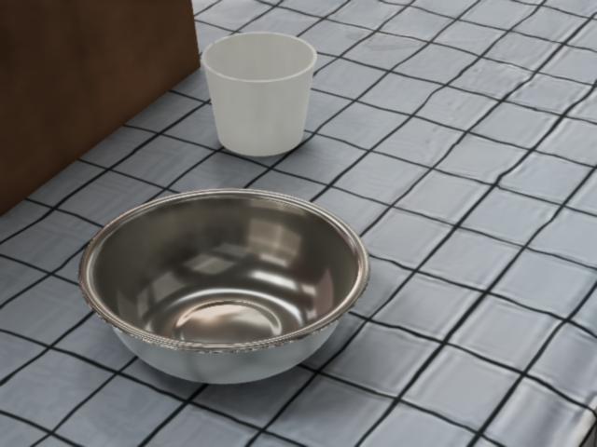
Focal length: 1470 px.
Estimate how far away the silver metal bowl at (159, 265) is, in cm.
64.3
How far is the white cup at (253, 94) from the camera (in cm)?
81.7
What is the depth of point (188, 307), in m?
0.695
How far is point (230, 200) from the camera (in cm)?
70.9
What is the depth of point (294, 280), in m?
0.703
